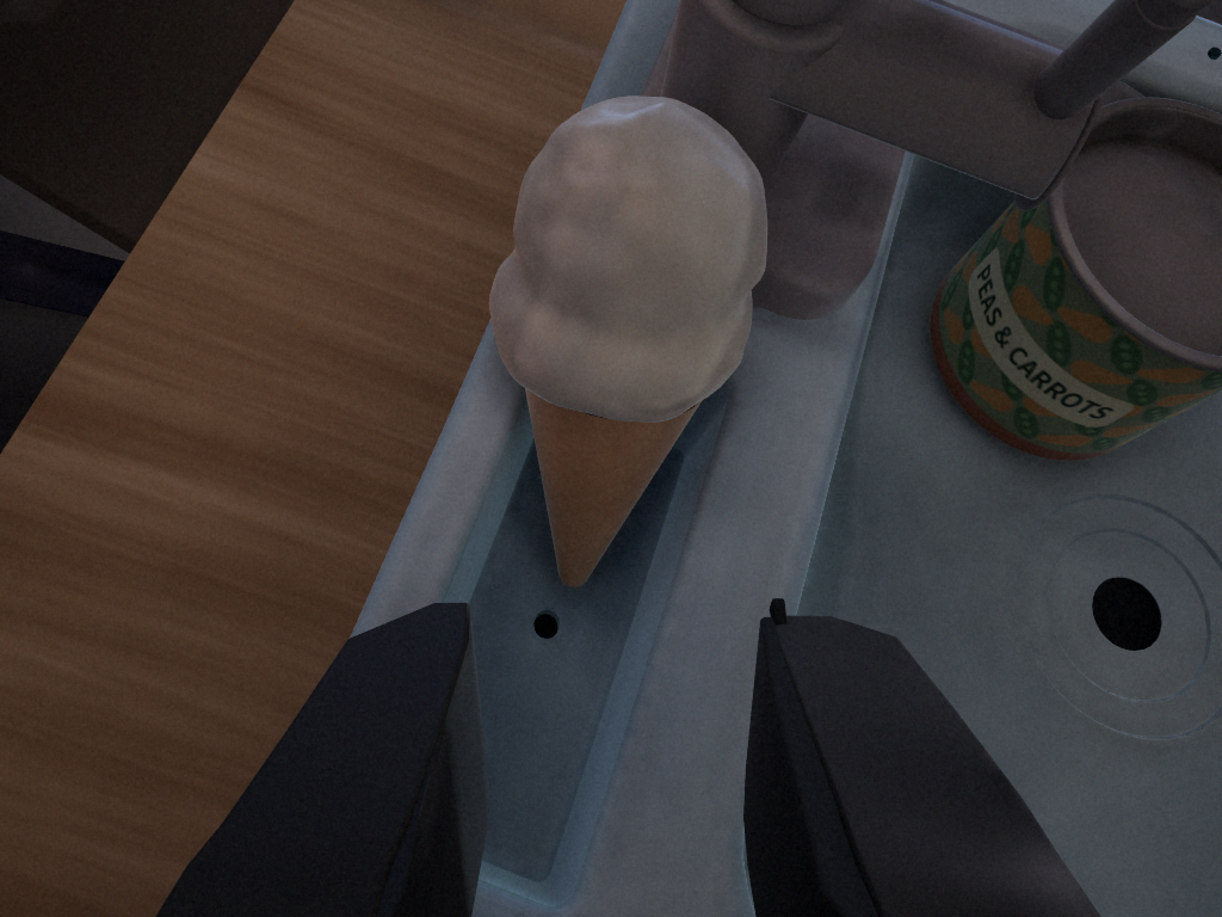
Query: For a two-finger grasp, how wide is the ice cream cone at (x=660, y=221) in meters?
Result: ~0.039 m
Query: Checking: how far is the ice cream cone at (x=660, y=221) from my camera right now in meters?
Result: ~0.127 m
